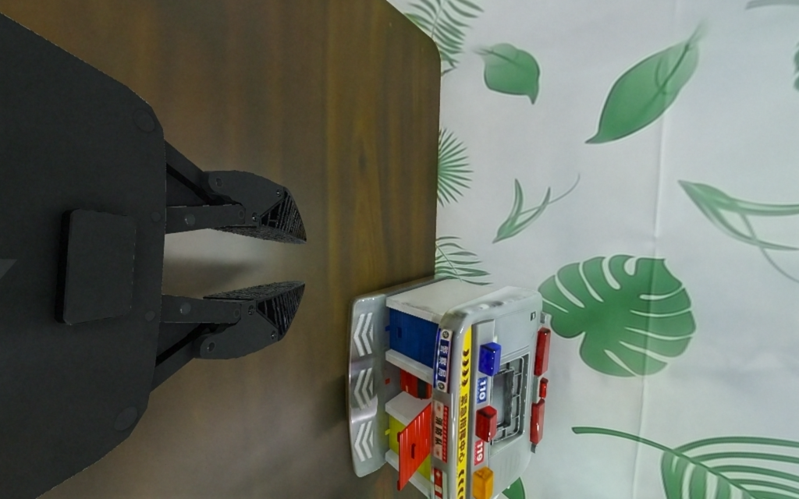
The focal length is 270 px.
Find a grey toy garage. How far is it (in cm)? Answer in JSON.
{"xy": [486, 358], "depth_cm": 26.3}
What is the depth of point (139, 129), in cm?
6.2
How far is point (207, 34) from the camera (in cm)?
19.9
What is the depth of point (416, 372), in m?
0.307
